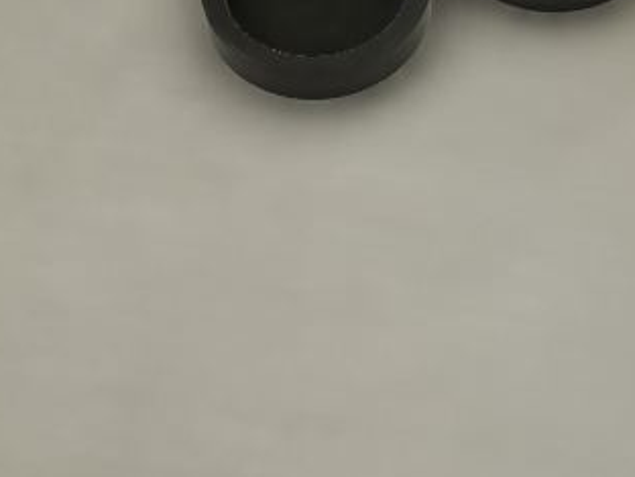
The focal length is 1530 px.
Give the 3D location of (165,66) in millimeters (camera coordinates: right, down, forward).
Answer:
(-21, -24, 212)

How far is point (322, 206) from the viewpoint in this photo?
200 mm

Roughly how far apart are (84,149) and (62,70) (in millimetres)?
14

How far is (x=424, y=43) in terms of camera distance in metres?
0.211

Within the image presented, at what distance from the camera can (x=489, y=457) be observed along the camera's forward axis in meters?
0.183

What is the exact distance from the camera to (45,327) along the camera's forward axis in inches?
7.65

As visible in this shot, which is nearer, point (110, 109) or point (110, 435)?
point (110, 435)

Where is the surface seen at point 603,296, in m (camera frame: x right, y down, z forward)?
(0.036, 0.007, 0.192)

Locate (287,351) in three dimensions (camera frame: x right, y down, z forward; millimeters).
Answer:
(-4, 14, 191)

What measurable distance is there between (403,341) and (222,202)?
0.101ft

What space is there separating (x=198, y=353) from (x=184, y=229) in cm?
1.8

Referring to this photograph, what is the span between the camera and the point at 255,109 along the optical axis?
0.682 feet

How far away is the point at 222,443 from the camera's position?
0.610 ft

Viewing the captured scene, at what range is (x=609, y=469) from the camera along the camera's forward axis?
18.2 cm

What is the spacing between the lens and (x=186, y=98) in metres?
0.209

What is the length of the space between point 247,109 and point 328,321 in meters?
0.034

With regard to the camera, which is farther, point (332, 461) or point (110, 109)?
point (110, 109)

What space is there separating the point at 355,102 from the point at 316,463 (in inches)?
2.02

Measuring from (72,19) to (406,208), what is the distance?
5.6 centimetres

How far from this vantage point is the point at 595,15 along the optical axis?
212 millimetres
